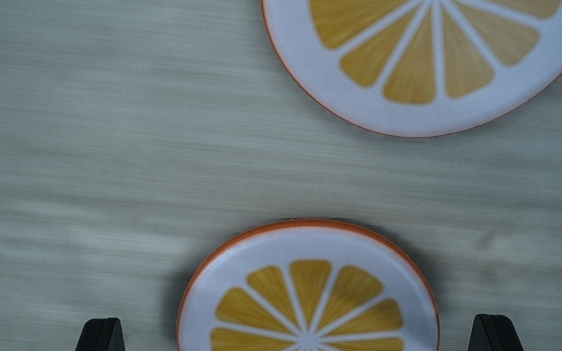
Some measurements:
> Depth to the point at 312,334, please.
about 14.4 cm
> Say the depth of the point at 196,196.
about 13.6 cm
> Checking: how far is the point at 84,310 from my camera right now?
about 15.2 cm
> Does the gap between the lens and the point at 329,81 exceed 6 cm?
yes
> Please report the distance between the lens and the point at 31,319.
about 15.3 cm
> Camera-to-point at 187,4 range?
about 11.6 cm
